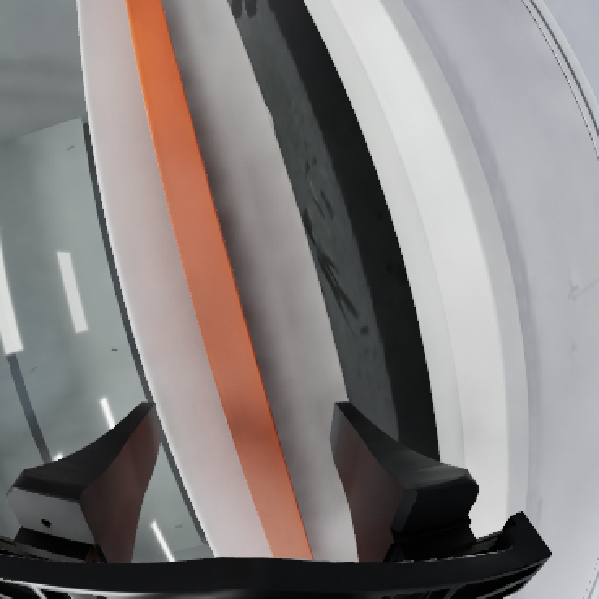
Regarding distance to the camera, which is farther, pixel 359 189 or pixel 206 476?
pixel 359 189

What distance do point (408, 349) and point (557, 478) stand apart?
0.554ft

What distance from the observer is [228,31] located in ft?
0.583

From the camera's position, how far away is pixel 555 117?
0.216m

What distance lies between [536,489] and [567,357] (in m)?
0.096

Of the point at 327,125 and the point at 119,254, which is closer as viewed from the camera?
the point at 119,254

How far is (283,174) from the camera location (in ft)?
0.614

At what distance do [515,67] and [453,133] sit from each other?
0.126 m

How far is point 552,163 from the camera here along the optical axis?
0.684 ft

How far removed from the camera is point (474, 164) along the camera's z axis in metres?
0.171

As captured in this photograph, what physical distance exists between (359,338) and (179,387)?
0.648 ft

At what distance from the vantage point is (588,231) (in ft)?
0.727

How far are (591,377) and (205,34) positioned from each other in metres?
0.369

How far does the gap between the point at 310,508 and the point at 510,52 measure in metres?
0.347

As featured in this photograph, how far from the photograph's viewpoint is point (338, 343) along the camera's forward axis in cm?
38.4

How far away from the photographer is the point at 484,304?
0.177 metres

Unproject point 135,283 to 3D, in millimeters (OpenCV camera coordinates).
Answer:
(-79, -7, 164)

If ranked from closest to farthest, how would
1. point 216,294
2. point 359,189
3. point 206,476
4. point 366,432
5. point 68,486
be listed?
point 68,486, point 366,432, point 216,294, point 206,476, point 359,189

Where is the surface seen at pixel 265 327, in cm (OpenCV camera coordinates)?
(-1.7, 1.4, 18.4)

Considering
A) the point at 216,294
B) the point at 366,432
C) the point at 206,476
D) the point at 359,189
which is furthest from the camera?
the point at 359,189

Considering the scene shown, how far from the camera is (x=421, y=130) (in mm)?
174

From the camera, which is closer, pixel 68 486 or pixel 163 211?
pixel 68 486

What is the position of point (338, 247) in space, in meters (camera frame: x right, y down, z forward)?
(0.035, -0.046, 0.320)
